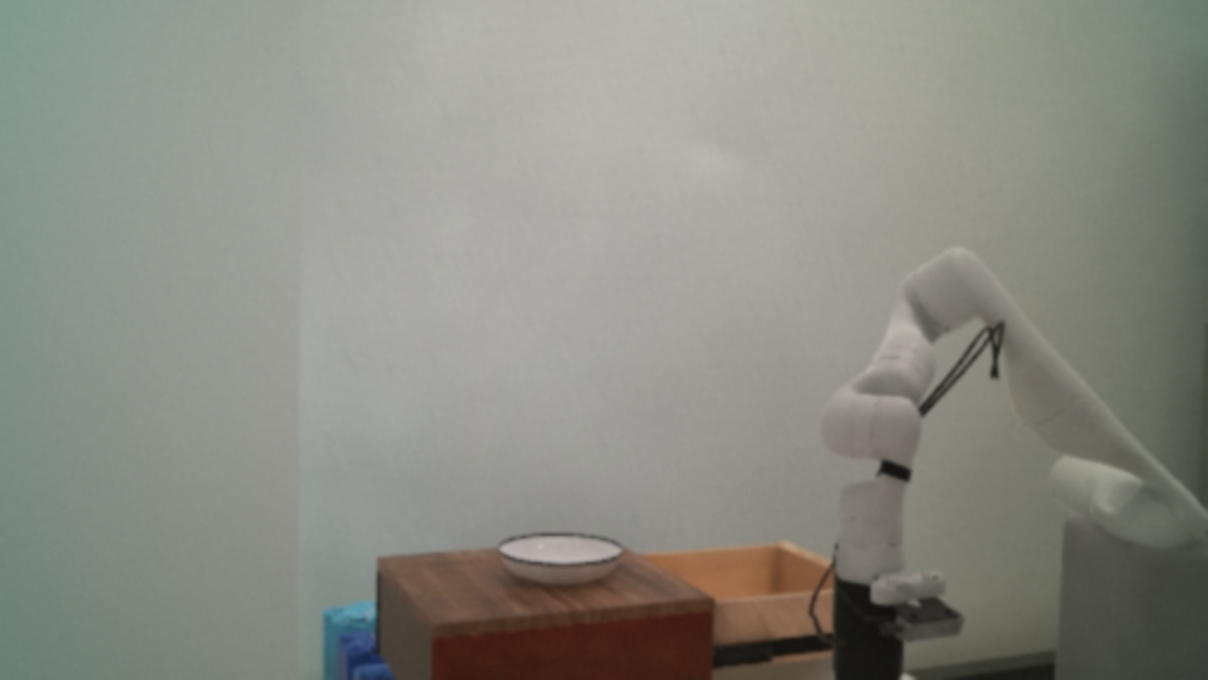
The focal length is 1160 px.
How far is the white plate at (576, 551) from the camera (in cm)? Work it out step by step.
Actual span ≈ 16.0 cm
Edge pixels: (503, 558), (620, 558)
Apparent span = 620 - 503 = 117 px
Distance = focal length × actual span / apparent span = 1160 × 16.0 / 117 = 158.6 cm
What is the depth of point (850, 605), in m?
1.170
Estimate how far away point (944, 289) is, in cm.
142.1
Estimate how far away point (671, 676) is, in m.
1.506
